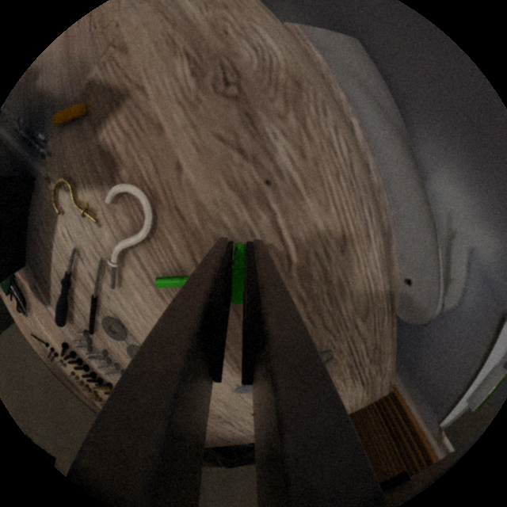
Prompt: Does the hand's line of travel pass the brass screw hook at pixel x=83, y=214 at a distance of 4.8cm or less? Yes or no?
Response: No

Prompt: Does the hand's line of travel pass the green wall plug at pixel x=173, y=282 at a distance of 2.3cm or less? Yes or no?
Response: No

Prompt: Does the hand's line of travel pass the white screw hook at pixel x=115, y=190 at a distance of 5cm or less? Yes or no?
Response: No

Prompt: Distance from the jaw tips to the orange wall plug at pixel x=79, y=109 along the approach axis in cm? A rough figure will do. Digits only.
Response: 1

